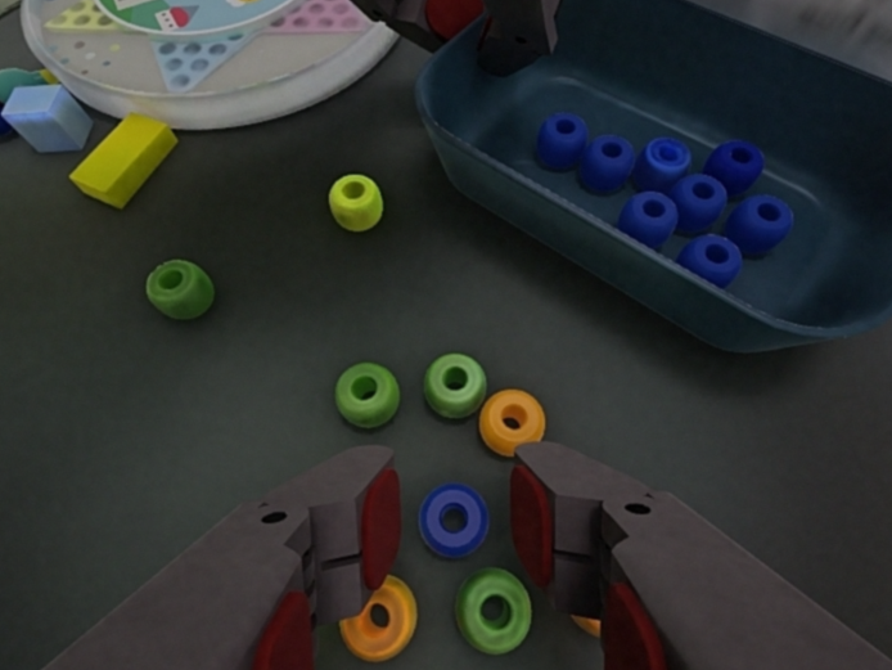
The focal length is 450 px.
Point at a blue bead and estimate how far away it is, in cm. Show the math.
Pixel: (450, 545)
Edges: (419, 520), (488, 520)
Size in pixels = 488 - 419 = 69 px
Real size ≈ 2.7 cm
Distance from the camera = focal length * real size / size in pixels = 450 * 2.7 / 69 = 17.6 cm
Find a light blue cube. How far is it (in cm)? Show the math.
Pixel: (57, 131)
Edges: (26, 140), (71, 95)
Size in pixels = sqrt((71 - 26)^2 + (140 - 95)^2) = 64 px
Real size ≈ 3.8 cm
Distance from the camera = focal length * real size / size in pixels = 450 * 3.8 / 64 = 26.7 cm
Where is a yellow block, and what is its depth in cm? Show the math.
Pixel: (139, 157)
Edges: (91, 196), (162, 122)
Size in pixels = sqrt((162 - 91)^2 + (196 - 122)^2) = 103 px
Real size ≈ 6.1 cm
Distance from the camera = focal length * real size / size in pixels = 450 * 6.1 / 103 = 26.7 cm
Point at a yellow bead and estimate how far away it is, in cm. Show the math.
Pixel: (352, 214)
Edges: (349, 175), (362, 230)
Size in pixels = sqrt((362 - 349)^2 + (230 - 175)^2) = 57 px
Real size ≈ 3.0 cm
Distance from the camera = focal length * real size / size in pixels = 450 * 3.0 / 57 = 23.7 cm
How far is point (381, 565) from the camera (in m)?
0.13
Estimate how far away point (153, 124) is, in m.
0.28
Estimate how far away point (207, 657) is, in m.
0.07
